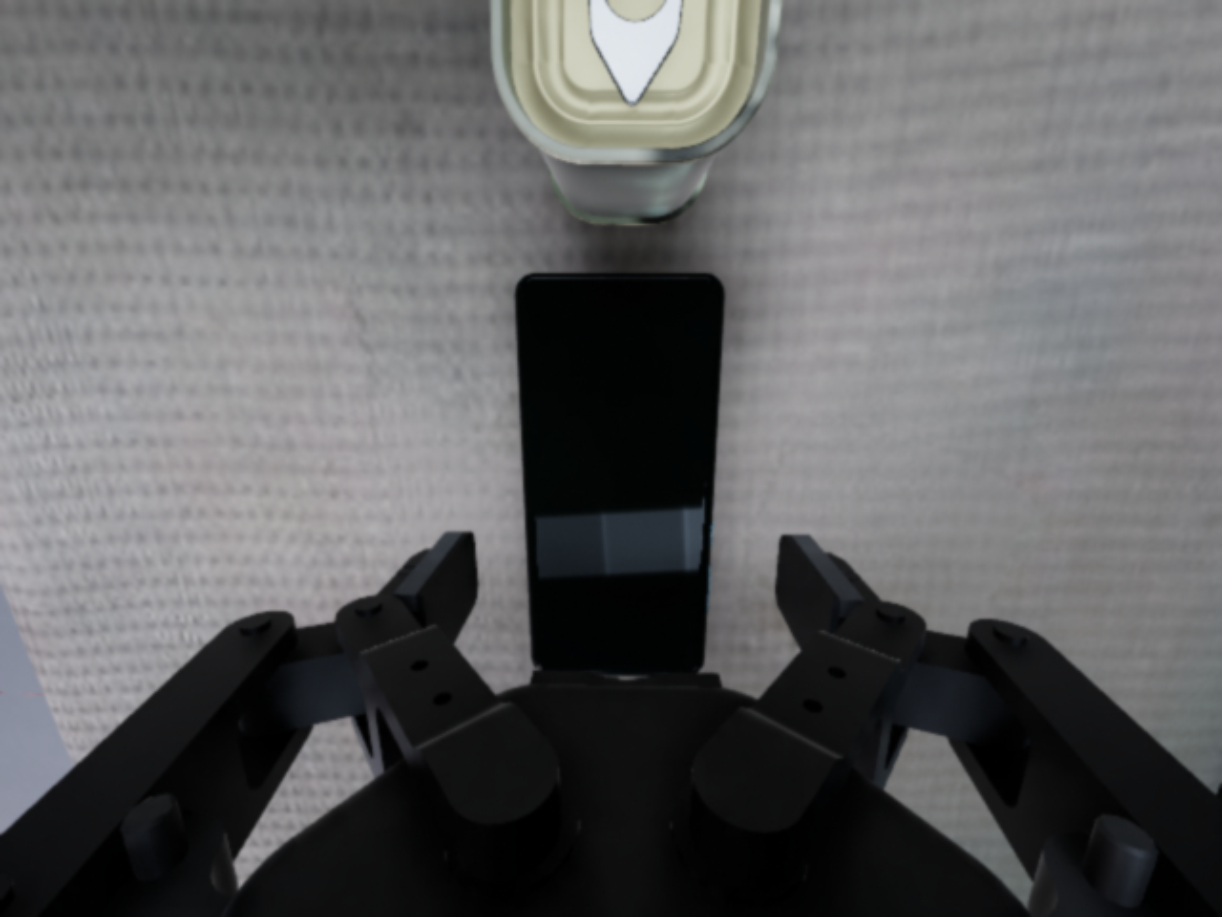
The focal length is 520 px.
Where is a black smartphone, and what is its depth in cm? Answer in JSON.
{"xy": [617, 379], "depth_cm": 18.7}
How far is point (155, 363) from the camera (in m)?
0.219
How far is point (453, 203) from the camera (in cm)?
20.1
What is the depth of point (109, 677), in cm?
26.1
